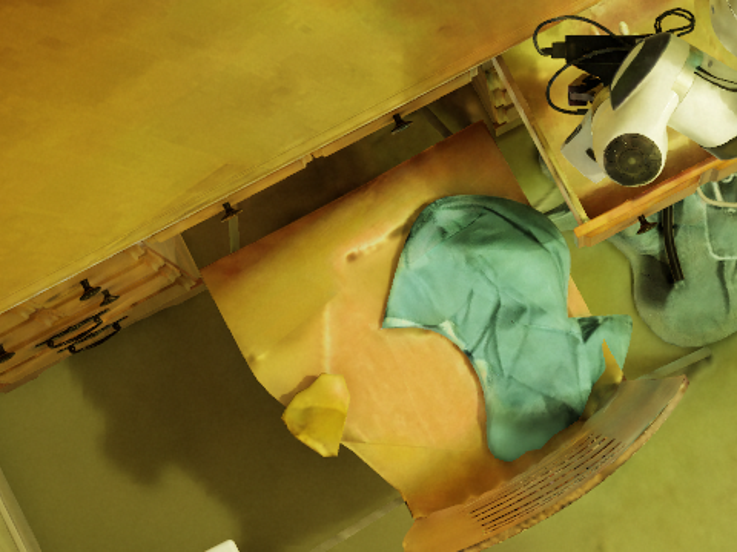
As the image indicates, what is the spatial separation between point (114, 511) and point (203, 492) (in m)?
0.144

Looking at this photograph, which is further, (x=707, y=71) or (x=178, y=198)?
(x=178, y=198)

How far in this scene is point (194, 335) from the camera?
14.579 ft

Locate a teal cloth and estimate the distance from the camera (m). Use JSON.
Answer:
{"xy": [533, 379], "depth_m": 3.943}

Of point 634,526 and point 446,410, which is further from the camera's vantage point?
point 634,526

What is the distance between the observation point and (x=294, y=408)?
3.963 m

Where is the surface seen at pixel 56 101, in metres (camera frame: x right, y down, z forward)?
(-0.410, -0.229, 3.708)

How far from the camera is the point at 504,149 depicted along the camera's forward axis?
4.433m

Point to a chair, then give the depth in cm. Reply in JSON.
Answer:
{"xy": [327, 284], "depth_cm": 401.6}

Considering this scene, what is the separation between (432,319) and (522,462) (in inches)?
9.33

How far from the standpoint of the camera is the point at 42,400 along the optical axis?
4453mm

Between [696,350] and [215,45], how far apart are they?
1067 millimetres

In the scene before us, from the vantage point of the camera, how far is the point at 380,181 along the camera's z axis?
4036 mm

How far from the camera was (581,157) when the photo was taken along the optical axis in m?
3.443

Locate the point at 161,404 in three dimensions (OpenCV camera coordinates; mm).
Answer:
(-324, 201, 4437)

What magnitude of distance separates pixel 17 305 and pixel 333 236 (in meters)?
0.500

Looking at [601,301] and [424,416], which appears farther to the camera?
[601,301]

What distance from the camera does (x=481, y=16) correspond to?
3.674m

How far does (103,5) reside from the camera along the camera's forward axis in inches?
146.26
